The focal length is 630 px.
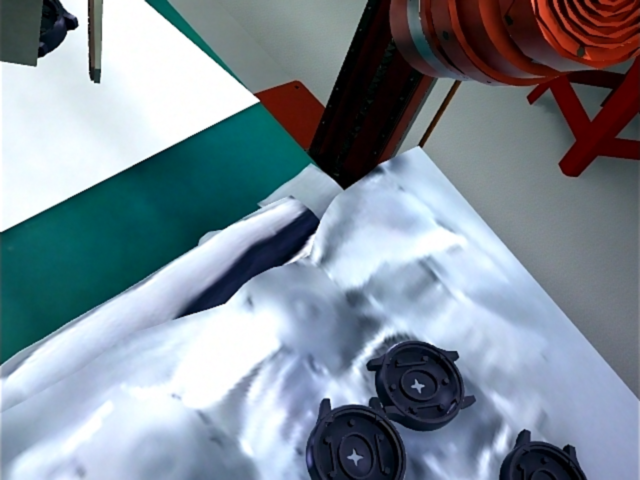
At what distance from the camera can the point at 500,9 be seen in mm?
226

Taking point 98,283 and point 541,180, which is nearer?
point 98,283

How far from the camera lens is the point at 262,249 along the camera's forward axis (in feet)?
1.232

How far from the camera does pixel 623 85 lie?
1.745m

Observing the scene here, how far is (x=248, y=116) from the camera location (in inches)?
23.04

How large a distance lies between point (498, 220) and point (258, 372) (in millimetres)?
1489

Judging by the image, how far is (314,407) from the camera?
0.316m

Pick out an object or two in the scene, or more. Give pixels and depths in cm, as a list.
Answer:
- watch case [330, 430]: 30.9 cm

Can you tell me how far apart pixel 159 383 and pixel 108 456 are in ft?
0.133

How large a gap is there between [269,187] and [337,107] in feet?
1.972

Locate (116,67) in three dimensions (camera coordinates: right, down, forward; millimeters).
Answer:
(-183, -155, 569)

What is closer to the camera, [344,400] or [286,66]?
[344,400]

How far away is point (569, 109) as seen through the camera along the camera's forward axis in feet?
6.309

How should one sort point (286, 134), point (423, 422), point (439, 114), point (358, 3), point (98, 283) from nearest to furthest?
point (423, 422) < point (98, 283) < point (286, 134) < point (439, 114) < point (358, 3)

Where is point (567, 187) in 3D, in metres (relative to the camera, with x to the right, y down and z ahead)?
(0.739, -0.157, 1.886)

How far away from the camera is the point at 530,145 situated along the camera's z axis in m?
1.956

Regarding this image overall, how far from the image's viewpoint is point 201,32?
1.814 meters

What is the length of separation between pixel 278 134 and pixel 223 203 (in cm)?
10.3
